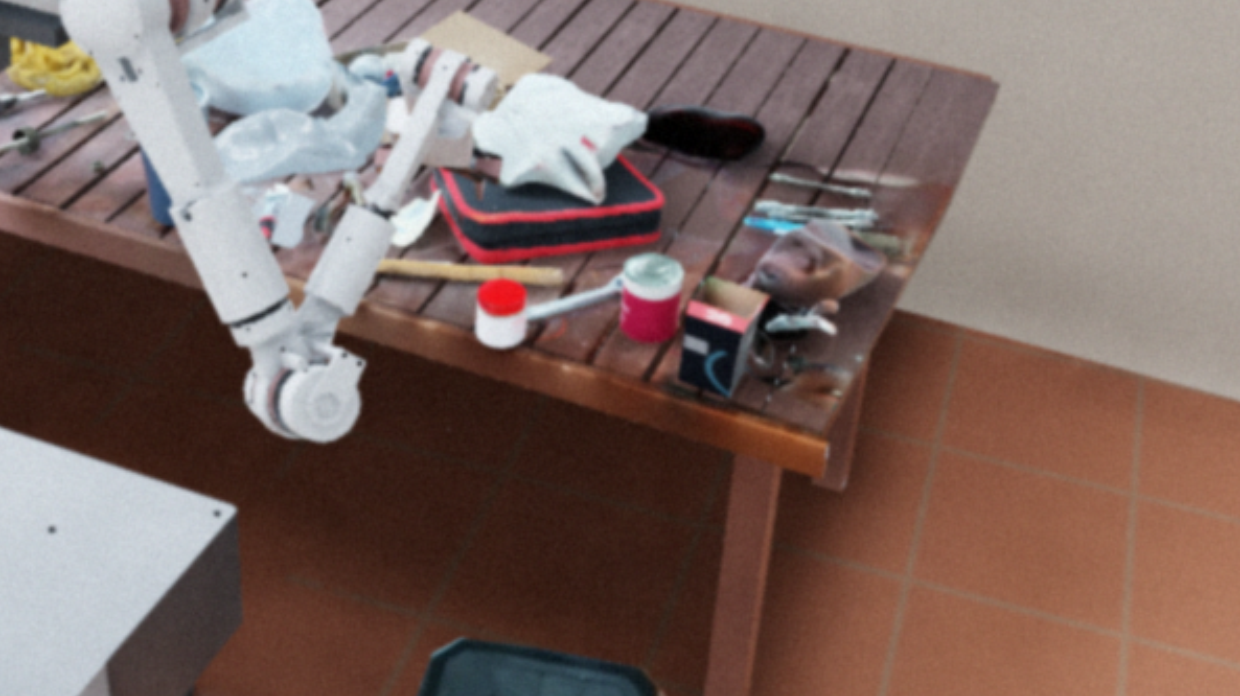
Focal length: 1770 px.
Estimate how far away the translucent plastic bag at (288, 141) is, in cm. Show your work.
Real size ≈ 8.9 cm
Edges: (284, 108), (292, 173)
Size in pixels = sqrt((292 - 284)^2 + (173 - 108)^2) = 65 px
Distance = focal length * real size / size in pixels = 1770 * 8.9 / 65 = 242.4 cm
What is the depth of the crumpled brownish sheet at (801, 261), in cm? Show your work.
Real size ≈ 10.6 cm
Edges: (776, 241), (844, 295)
Size in pixels = sqrt((844 - 776)^2 + (295 - 241)^2) = 87 px
Distance = focal length * real size / size in pixels = 1770 * 10.6 / 87 = 215.7 cm
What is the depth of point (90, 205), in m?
2.220
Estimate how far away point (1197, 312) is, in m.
3.188
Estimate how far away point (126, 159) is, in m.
2.338
